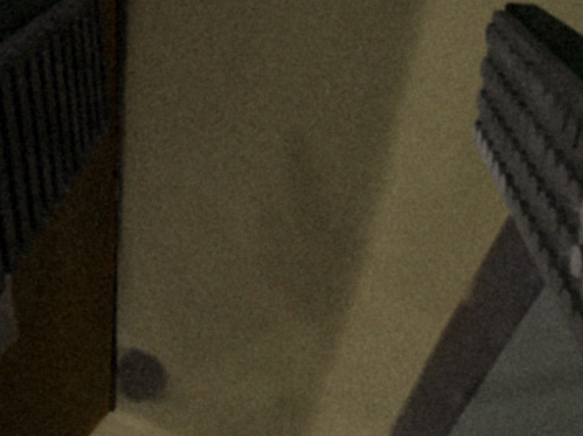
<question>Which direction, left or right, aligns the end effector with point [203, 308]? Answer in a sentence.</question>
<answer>The answer is left.</answer>
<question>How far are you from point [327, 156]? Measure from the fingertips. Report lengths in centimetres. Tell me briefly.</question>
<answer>17.8 cm in a straight line.</answer>
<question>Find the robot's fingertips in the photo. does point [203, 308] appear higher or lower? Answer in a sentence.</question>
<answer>In the photo, point [203, 308] appears lower than the robot's fingertips.</answer>
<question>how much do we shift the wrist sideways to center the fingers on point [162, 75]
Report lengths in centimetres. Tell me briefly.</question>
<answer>Should be 5.9 cm left.</answer>
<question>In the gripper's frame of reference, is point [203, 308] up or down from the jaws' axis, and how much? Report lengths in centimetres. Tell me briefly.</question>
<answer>Approximately 18.0 cm down.</answer>
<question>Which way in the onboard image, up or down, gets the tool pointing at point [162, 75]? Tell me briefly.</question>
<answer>Down.</answer>
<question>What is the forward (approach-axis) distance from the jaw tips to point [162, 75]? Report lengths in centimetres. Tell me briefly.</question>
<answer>18.3 cm more.</answer>
